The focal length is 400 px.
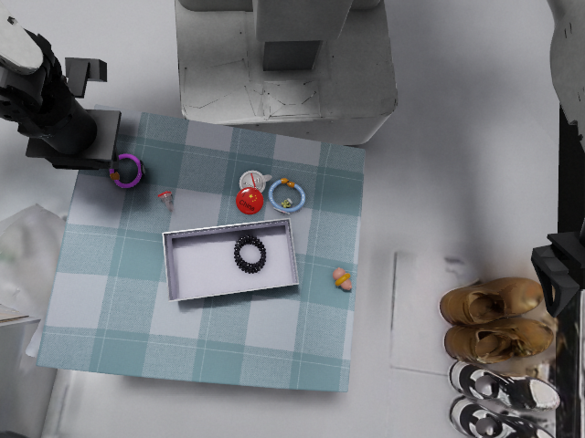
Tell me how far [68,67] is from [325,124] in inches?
22.38

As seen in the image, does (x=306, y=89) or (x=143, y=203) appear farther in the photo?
(x=306, y=89)

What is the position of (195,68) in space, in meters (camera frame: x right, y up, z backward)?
(-0.218, 0.336, -0.888)

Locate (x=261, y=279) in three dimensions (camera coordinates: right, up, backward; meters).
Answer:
(-0.049, -0.097, -0.633)

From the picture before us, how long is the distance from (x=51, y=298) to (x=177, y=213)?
223 millimetres

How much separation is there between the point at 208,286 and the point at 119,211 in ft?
0.610

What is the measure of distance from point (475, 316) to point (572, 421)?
0.355m

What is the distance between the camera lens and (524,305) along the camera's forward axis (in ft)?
3.524

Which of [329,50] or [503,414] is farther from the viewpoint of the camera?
[503,414]

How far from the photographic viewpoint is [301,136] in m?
0.997

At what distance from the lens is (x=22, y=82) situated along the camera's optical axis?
0.344m

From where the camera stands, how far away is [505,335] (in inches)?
40.08

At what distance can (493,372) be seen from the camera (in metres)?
1.053

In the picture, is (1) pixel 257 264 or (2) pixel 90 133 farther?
(1) pixel 257 264

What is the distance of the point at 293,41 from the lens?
2.645ft

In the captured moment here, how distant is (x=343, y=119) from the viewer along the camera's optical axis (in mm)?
912

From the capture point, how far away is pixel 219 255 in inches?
24.87
